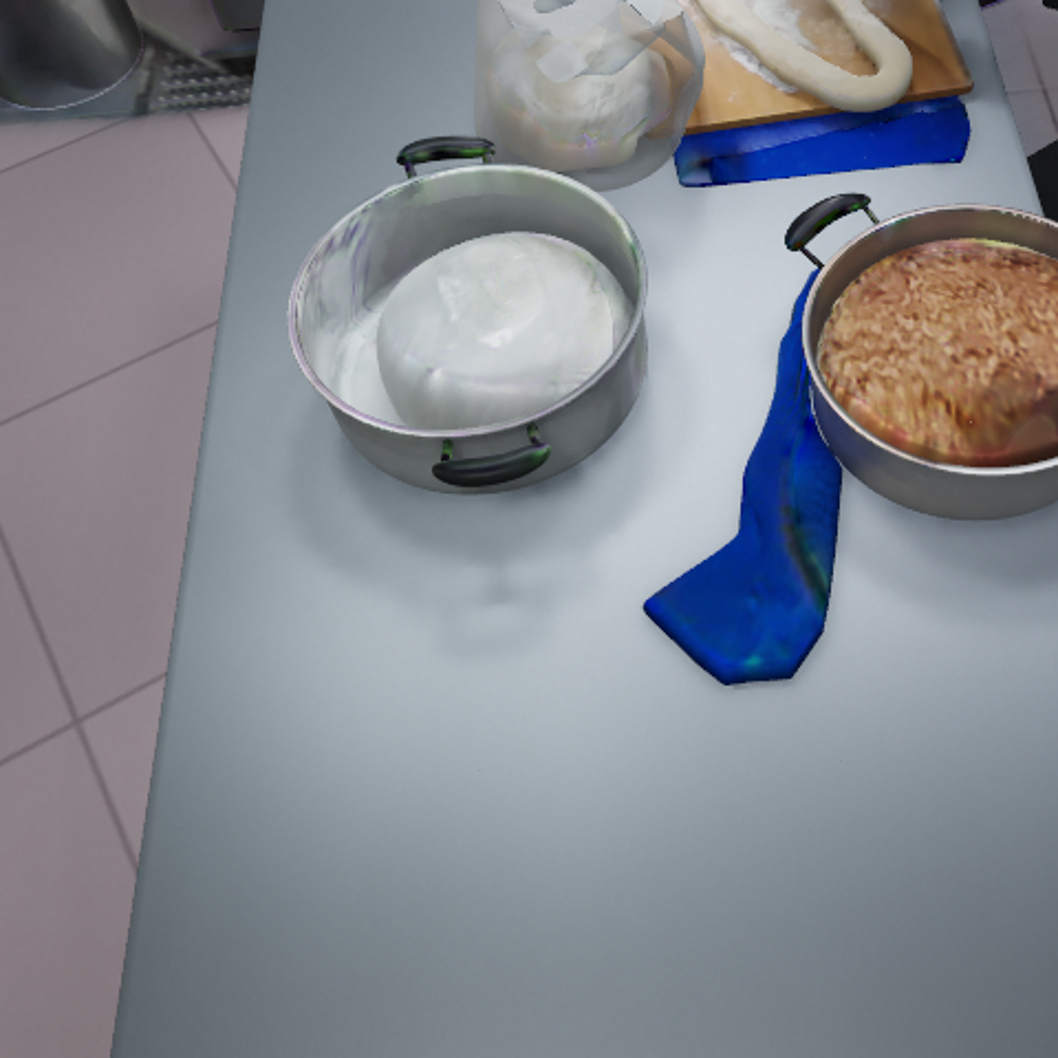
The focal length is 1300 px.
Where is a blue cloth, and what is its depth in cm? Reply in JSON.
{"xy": [803, 146], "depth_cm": 131.2}
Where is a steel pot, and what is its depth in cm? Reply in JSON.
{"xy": [1048, 488], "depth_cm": 104.0}
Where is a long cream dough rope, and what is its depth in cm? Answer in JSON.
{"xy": [792, 69], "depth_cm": 132.0}
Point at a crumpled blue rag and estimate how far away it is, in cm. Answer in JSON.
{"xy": [719, 613], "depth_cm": 102.7}
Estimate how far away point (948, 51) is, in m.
1.360
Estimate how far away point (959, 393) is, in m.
1.062
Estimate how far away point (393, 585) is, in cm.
107.1
